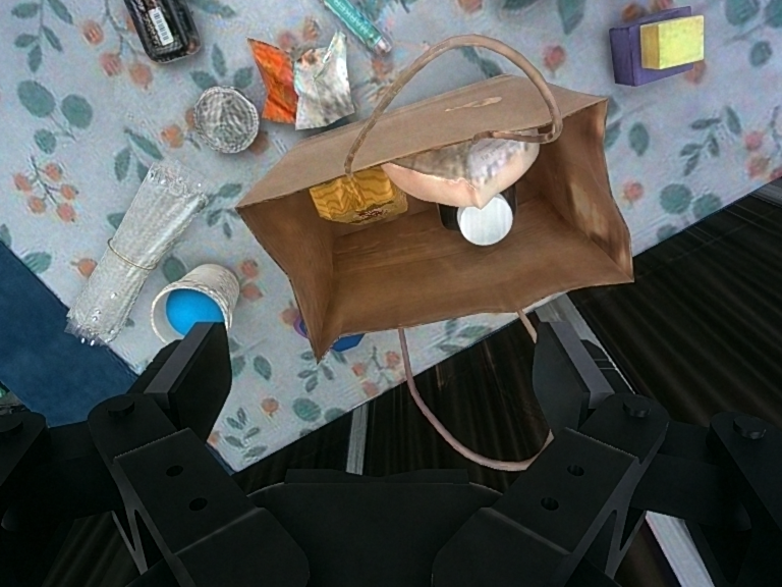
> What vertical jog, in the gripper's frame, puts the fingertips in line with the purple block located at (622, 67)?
up: 0.067 m
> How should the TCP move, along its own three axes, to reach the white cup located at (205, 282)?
left: 0.177 m, then down: 0.124 m, then forward: 0.350 m
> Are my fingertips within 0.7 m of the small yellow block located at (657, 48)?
yes
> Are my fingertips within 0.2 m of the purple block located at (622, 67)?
no
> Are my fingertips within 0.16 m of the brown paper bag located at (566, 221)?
no
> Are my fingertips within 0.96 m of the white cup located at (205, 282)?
yes
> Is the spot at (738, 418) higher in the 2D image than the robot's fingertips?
no
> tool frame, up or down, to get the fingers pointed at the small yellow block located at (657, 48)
up
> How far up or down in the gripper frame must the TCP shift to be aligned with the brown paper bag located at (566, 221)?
down: 0.043 m
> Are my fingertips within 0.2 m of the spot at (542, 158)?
no
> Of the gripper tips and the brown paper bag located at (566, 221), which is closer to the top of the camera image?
the brown paper bag located at (566, 221)
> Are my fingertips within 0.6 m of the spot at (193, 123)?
yes
